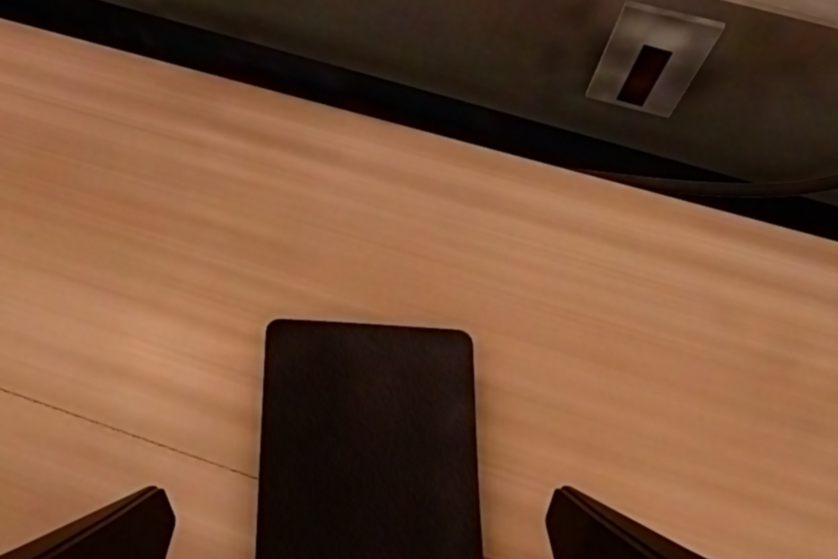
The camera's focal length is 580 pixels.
For the point at x=708, y=521 versus the point at x=789, y=354, the item nearer the tool tip is the point at x=708, y=521.
In the gripper's forward direction, the gap from the tips to the point at x=3, y=173 measures 136 mm.
Relative to the gripper, the point at x=3, y=173 is on the left.
